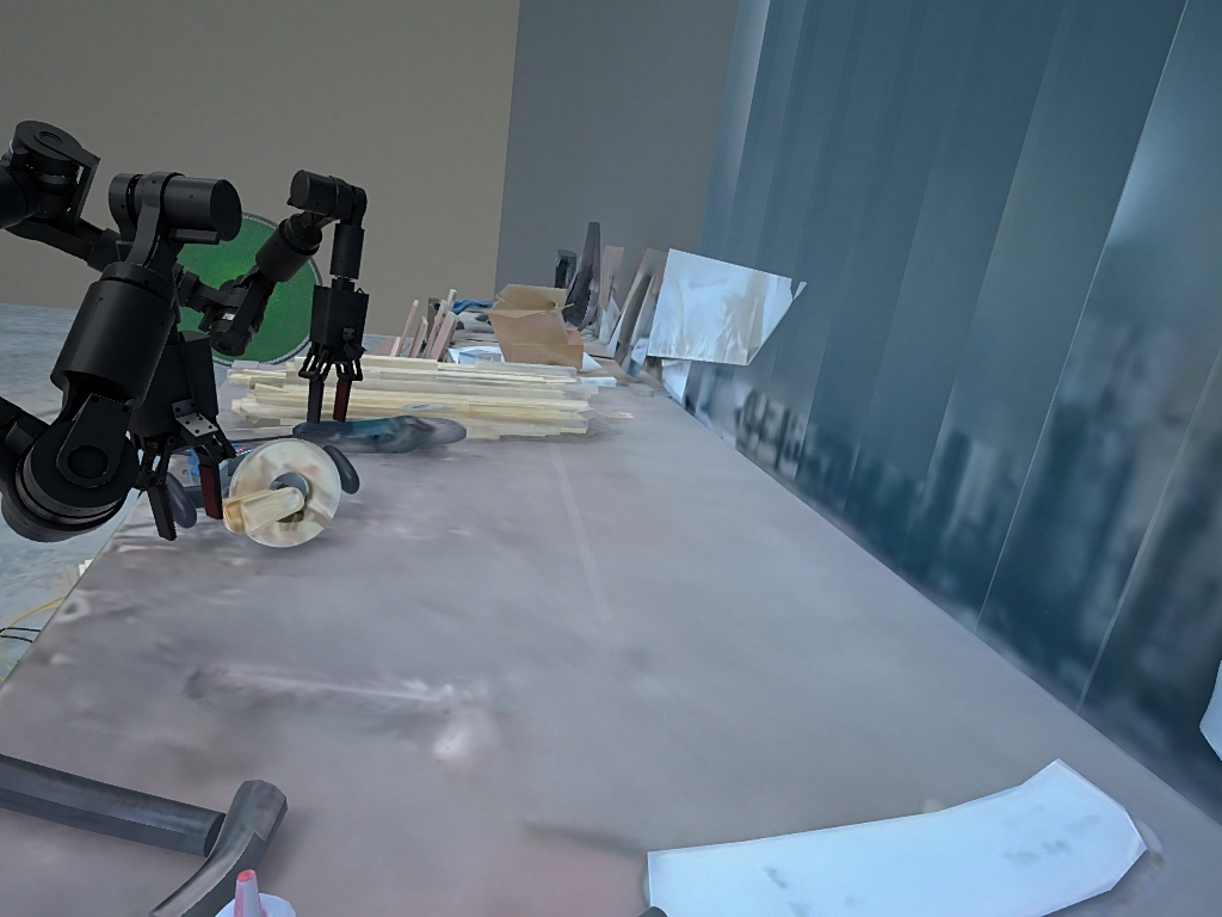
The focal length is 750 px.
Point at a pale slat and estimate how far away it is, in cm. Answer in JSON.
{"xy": [397, 374], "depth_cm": 174.8}
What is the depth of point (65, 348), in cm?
64.8
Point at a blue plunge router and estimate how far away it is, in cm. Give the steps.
Position in the image: (266, 500)
Endpoints: (286, 438), (295, 545)
Span in pixels = sqrt((295 - 286)^2 + (545 - 438)^2) = 107 px
Physical span: about 16.0 cm
Distance from the camera = focal length * physical span / span in pixels = 750 * 16.0 / 107 = 112.1 cm
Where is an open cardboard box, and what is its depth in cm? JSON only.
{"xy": [526, 330], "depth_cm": 230.0}
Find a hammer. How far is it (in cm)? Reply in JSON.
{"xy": [235, 837], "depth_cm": 58.2}
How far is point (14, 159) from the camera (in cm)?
109.4
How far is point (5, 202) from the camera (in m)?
1.08
